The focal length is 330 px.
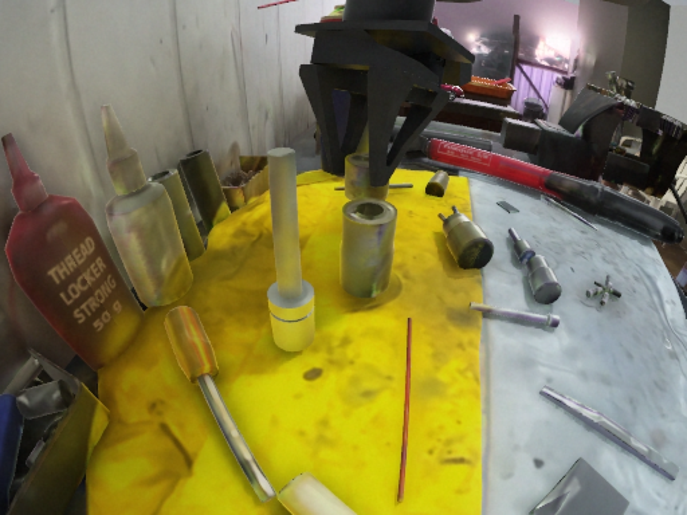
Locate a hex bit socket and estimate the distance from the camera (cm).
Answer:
(291, 298), 15.1 cm

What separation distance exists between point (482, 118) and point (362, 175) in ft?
3.33

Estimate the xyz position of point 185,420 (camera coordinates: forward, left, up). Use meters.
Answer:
(0.131, 0.075, -0.078)

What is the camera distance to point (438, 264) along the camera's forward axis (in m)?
0.22

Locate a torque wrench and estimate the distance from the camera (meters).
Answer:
(647,215), 0.253 meters

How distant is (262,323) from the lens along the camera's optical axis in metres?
0.18

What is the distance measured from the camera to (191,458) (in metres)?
0.12

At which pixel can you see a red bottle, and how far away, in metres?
[75,303], 0.128 metres

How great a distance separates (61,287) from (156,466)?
0.317 feet

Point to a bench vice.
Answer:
(596,118)

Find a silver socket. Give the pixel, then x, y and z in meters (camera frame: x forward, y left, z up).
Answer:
(364, 232), at (0.168, -0.011, 0.013)

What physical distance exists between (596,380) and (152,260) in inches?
10.67

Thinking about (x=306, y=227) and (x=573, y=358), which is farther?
(x=306, y=227)

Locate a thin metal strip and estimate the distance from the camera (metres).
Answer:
[639, 451], 0.098 metres

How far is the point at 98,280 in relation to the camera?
0.465ft

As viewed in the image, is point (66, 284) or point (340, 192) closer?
point (66, 284)

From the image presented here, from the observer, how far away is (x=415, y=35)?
0.467 ft

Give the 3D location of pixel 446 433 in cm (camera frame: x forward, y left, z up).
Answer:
(12.7, -4.6, -7.9)

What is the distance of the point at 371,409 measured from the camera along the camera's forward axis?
14.0 centimetres

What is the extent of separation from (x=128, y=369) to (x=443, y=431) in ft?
0.55

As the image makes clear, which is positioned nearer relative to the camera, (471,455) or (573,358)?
(471,455)

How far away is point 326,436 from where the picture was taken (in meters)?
0.13

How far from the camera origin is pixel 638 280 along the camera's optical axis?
211 mm
